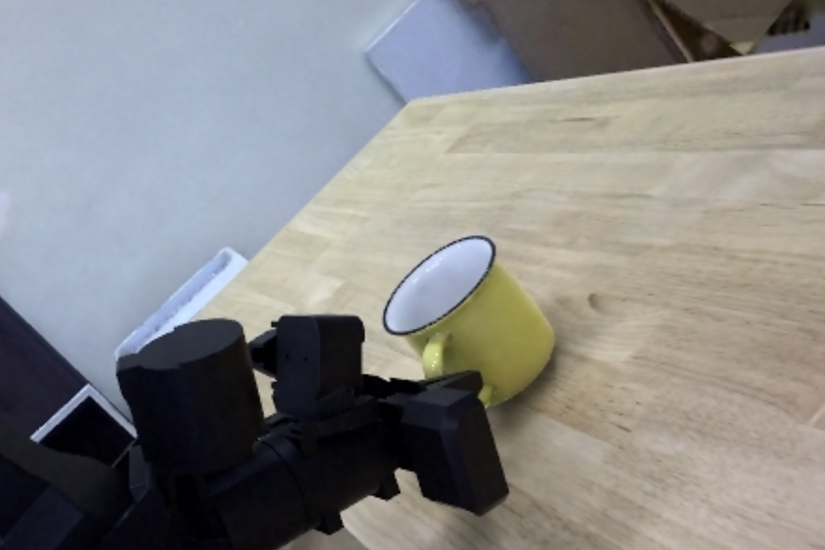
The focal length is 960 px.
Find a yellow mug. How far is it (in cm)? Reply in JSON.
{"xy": [483, 326], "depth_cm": 63.6}
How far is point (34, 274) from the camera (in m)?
2.173
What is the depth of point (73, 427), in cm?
190.1
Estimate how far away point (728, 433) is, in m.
0.507
